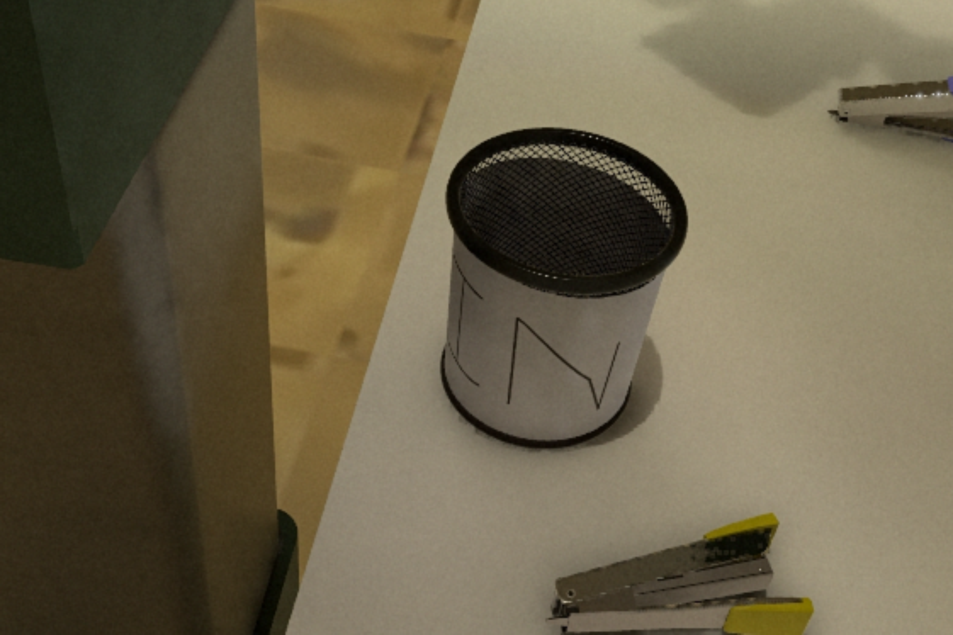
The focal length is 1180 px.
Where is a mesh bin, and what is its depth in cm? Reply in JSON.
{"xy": [575, 304], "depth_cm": 41.9}
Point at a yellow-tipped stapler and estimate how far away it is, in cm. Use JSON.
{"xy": [659, 581], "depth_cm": 42.3}
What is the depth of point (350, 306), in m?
1.973
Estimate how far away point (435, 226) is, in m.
0.569
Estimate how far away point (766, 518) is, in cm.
44.3
